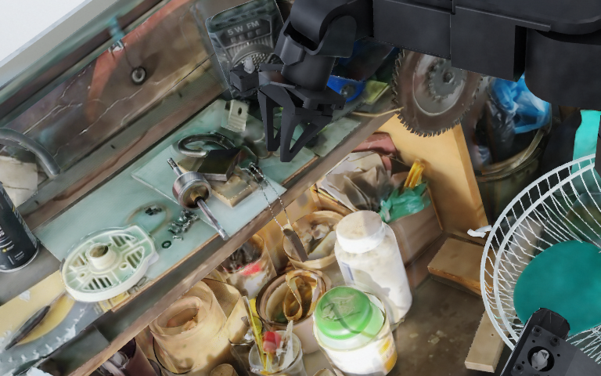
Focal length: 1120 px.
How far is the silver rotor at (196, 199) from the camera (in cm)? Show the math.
Real span ≈ 4.2 cm
Opposite edges: (184, 209), (211, 189)
Span in the image = √((211 − 184)² + (209 − 189)²) = 34 px
Distance from the camera = focal length × real span / span in the image = 1120 × 4.2 / 34 = 138.4 cm
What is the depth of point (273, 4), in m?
1.488
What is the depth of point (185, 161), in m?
1.462
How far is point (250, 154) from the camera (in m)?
1.425
